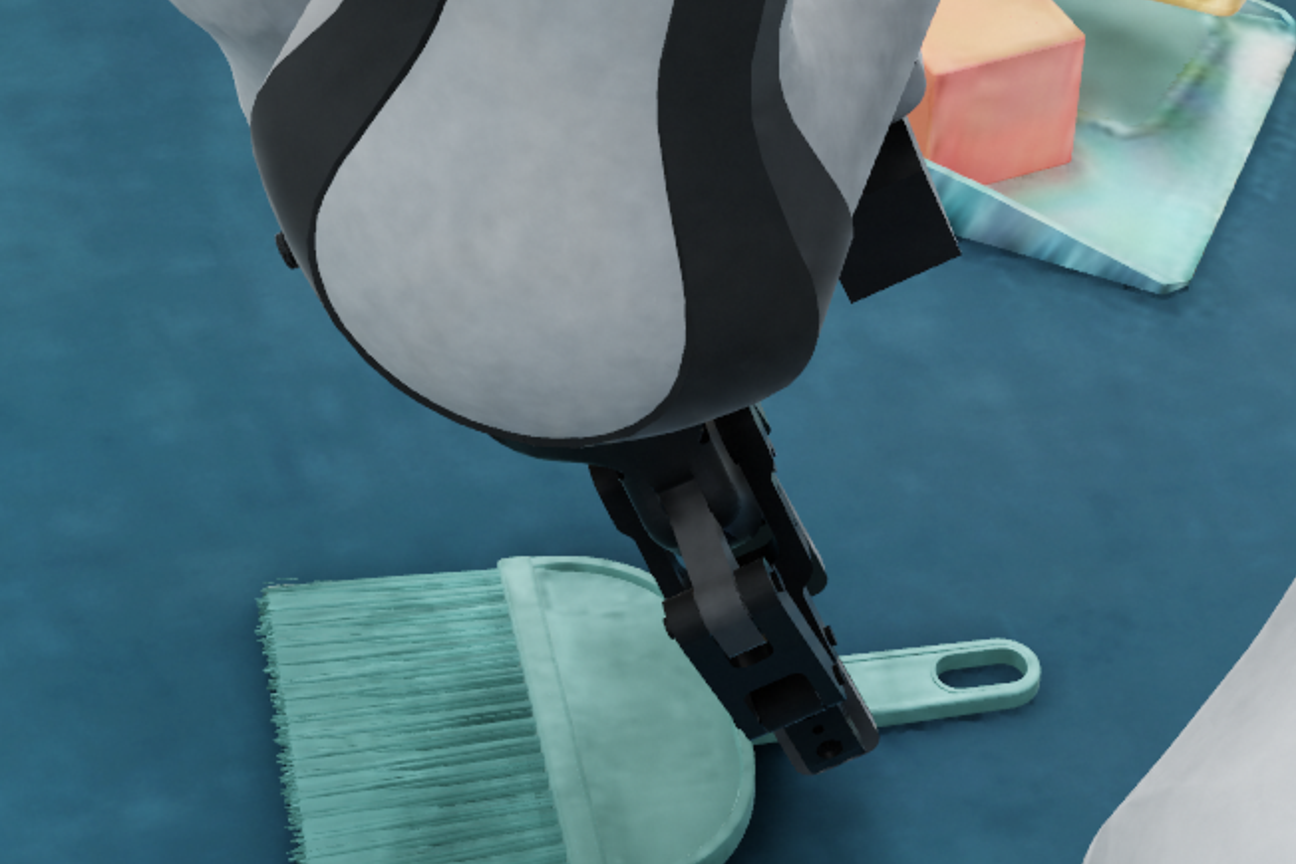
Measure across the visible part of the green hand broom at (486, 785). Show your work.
True span ≈ 11.5 cm
Endpoints: (290, 813), (752, 748)
Apparent span = √((752 − 290)² + (813 − 748)²) = 467 px
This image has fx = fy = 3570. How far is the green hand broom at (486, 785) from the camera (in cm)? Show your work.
Depth = focal length × true span / apparent span = 3570 × 11.5 / 467 = 87.9 cm
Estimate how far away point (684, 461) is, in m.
0.773
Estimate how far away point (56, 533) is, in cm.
93.7
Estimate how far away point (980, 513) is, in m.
0.955
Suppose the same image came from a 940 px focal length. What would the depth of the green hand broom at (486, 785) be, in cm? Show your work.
Depth = focal length × true span / apparent span = 940 × 11.5 / 467 = 23.1 cm
